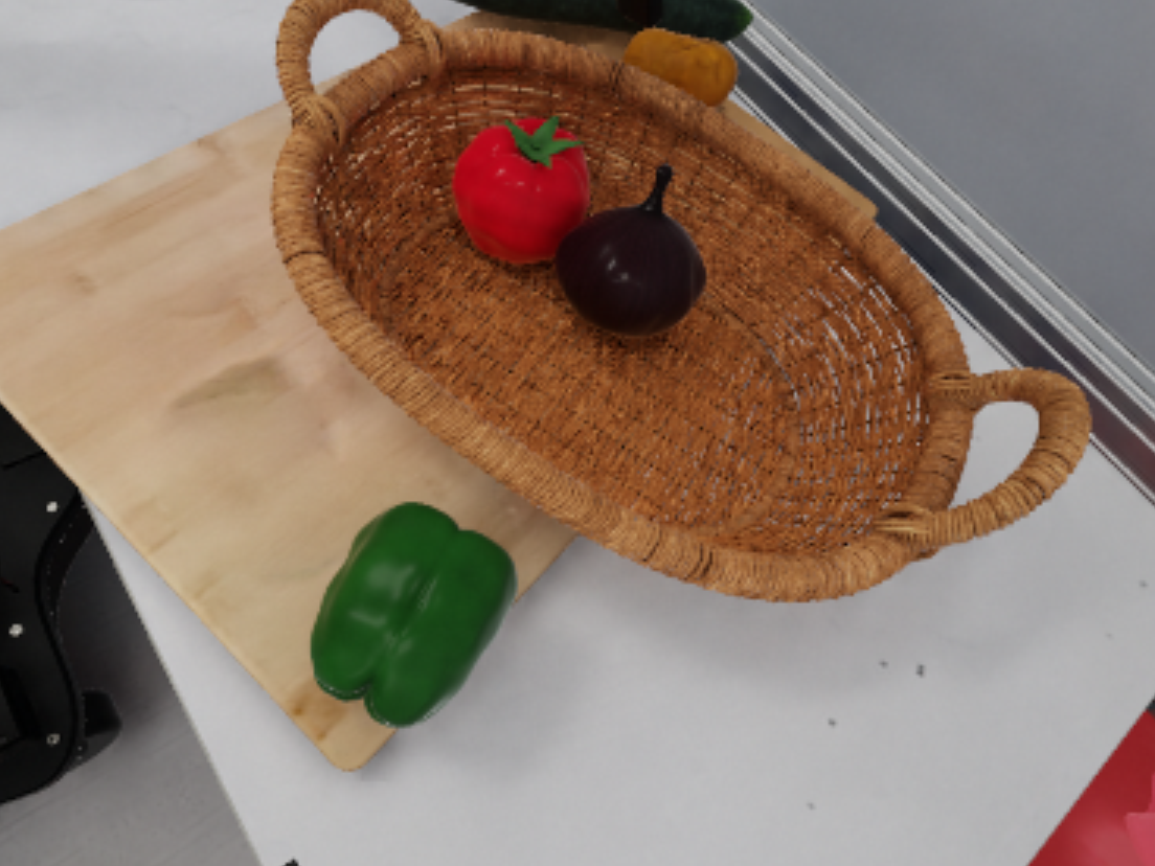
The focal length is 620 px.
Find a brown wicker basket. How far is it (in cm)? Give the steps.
Position in the image: (359, 315)
Opposite edges: (279, 83), (981, 539)
Size in pixels = √((981 - 279)² + (539 - 83)²) = 837 px
Physical size ≈ 37.8 cm
Distance from the camera = focal length × physical size / size in pixels = 620 × 37.8 / 837 = 28.0 cm
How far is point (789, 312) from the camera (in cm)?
39.7
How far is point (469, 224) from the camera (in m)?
0.372
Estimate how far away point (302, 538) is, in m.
0.313
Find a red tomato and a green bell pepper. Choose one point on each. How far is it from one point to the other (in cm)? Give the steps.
Red tomato: pixel (497, 177), depth ≈ 34.2 cm
Green bell pepper: pixel (387, 641), depth ≈ 23.0 cm
Difference across the image ≈ 23.2 cm
Depth difference = 34.2 - 23.0 = 11.2 cm
Distance = √(difference across the image² + depth difference²) = √(23.2² + 11.2²) = 25.8 cm
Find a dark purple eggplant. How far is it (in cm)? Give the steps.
Position in the image: (666, 271)
Opposite edges: (601, 210), (680, 322)
Size in pixels = √((680 - 601)² + (322 - 210)²) = 137 px
Physical size ≈ 7.7 cm
Distance from the camera = focal length × physical size / size in pixels = 620 × 7.7 / 137 = 34.8 cm
